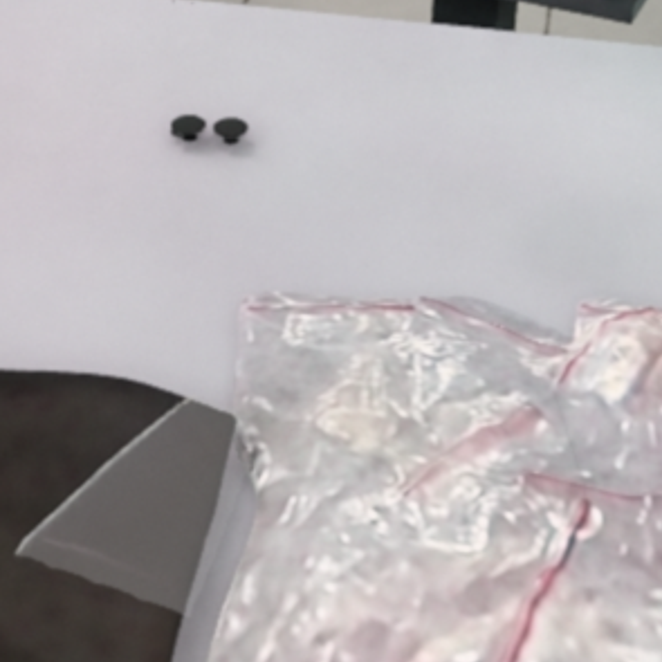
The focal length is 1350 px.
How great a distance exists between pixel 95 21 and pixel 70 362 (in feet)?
0.940

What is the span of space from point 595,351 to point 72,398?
0.189 m

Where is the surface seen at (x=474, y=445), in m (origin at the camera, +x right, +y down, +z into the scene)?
(0.049, 0.039, 0.463)

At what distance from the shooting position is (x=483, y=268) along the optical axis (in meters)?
0.561

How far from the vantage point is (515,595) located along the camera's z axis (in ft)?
1.345

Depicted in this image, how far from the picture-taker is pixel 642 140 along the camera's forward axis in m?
0.645

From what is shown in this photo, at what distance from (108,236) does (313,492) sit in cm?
18.1

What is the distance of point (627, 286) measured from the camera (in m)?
0.552

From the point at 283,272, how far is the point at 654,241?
16.1cm

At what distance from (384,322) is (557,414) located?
0.275 ft

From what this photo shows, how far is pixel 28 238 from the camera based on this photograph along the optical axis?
0.575m

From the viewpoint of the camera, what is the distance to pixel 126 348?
20.43 inches

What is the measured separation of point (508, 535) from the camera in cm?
43.0

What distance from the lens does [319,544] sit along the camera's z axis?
429mm

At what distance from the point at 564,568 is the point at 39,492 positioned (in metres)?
0.166

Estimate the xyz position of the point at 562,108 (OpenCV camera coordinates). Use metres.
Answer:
(0.115, -0.111, 0.668)

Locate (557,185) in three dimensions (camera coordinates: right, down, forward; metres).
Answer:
(0.103, -0.067, 0.613)

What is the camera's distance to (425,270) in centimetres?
56.0
